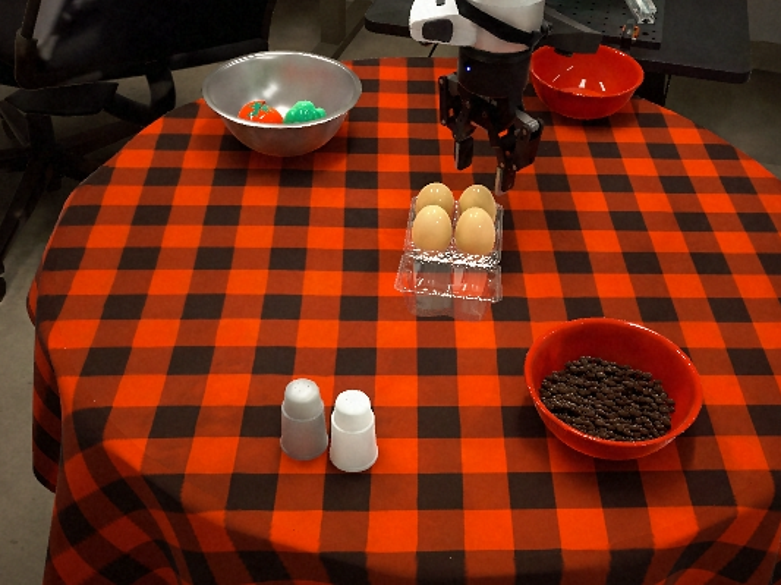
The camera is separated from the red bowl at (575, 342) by 94.8 cm.
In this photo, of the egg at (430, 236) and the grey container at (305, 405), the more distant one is the egg.
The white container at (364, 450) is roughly 3.8 cm across.
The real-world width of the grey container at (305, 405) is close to 3.8 cm.
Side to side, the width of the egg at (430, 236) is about 4.3 cm.
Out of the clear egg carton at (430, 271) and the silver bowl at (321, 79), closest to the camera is the clear egg carton.
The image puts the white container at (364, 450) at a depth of 84.3 cm.
